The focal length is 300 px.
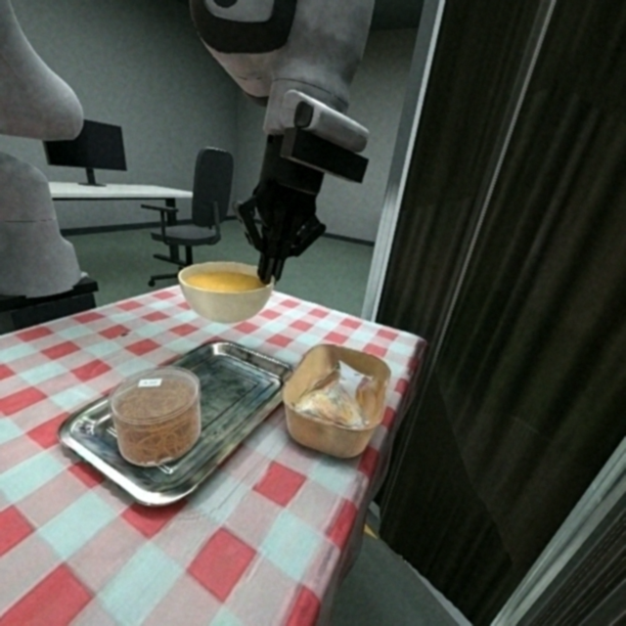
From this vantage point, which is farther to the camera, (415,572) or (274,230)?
(415,572)

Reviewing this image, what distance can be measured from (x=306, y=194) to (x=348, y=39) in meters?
0.149

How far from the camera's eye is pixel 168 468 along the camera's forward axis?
30.5 centimetres

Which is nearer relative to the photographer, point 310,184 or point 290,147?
point 290,147

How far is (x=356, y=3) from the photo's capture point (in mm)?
283

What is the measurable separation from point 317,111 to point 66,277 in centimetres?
63.6

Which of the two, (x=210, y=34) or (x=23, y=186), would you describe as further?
(x=23, y=186)

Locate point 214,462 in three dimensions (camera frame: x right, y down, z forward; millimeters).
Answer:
(-98, 149, 302)

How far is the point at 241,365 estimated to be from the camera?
18.87 inches

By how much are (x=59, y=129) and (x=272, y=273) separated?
50.6cm

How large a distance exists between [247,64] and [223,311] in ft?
0.868

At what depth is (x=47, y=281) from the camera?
59.3 centimetres

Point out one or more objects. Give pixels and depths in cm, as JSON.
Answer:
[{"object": "bowl", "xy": [210, 307], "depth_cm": 34.1}, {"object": "clear jar", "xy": [145, 446], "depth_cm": 29.1}, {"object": "clear plastic bag", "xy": [325, 398], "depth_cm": 34.4}]

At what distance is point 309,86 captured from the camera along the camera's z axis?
298 millimetres

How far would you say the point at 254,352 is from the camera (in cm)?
49.1

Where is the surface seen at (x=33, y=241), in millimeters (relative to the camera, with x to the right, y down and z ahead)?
(-523, -135, 564)

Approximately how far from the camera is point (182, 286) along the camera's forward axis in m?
0.346

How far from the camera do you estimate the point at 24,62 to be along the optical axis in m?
0.473
